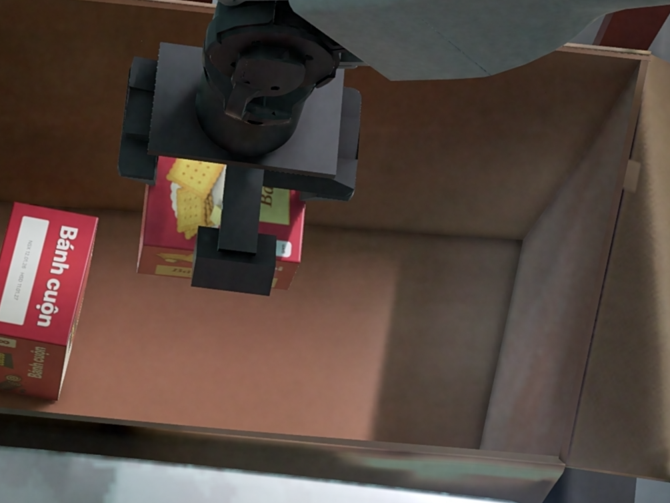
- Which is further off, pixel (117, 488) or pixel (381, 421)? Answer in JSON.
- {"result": "pixel (381, 421)"}
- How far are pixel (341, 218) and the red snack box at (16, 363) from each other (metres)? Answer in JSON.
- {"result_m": 0.28}
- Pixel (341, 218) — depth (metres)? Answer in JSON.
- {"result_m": 1.76}
